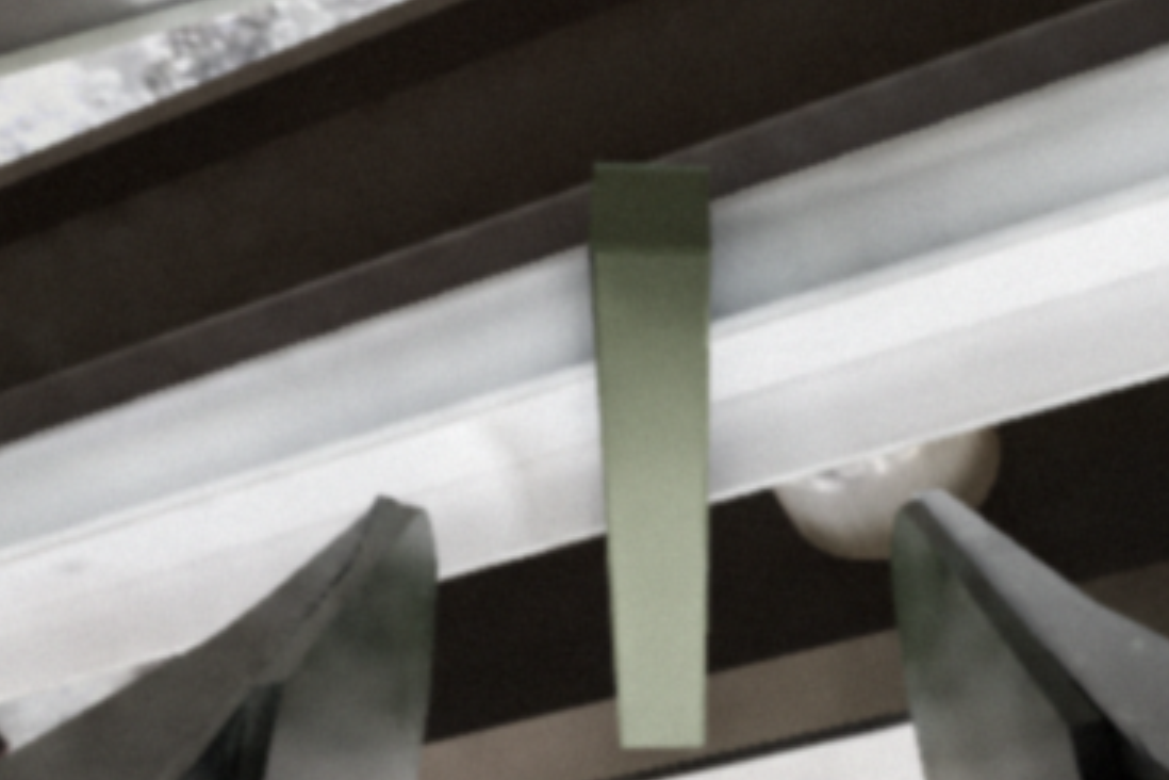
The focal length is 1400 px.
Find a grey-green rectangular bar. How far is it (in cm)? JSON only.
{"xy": [656, 583], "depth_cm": 16.6}
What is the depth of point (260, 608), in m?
0.11
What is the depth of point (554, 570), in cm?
30.0
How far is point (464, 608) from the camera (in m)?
0.30
